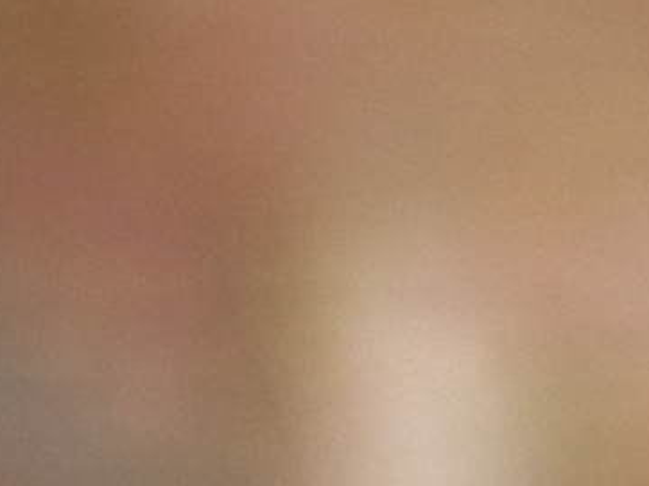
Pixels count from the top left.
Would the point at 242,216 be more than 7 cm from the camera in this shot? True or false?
False
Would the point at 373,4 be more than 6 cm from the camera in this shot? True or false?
False
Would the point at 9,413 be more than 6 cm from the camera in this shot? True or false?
False
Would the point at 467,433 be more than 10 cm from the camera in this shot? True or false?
False
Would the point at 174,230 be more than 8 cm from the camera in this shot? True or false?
False
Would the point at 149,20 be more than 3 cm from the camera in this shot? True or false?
True
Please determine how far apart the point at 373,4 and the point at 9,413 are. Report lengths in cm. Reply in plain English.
Just about 1.6 cm.
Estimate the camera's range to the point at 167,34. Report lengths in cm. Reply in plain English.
It's about 4.4 cm away.
